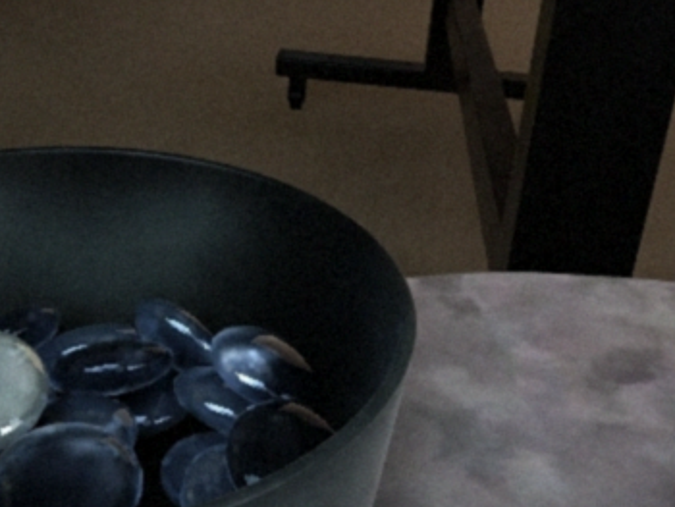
(1) Depth estimate for the point at (434, 51), please. Report lengths in centimetres. Tell me briefly.
Solution: Depth: 174.4 centimetres.
(2) Depth estimate for the point at (39, 282), please. Report lengths in centimetres. Tell me briefly.
Solution: Depth: 16.3 centimetres.
(3) Depth estimate for the point at (301, 338), please. Report lengths in centimetres. Tell me briefly.
Solution: Depth: 15.5 centimetres.
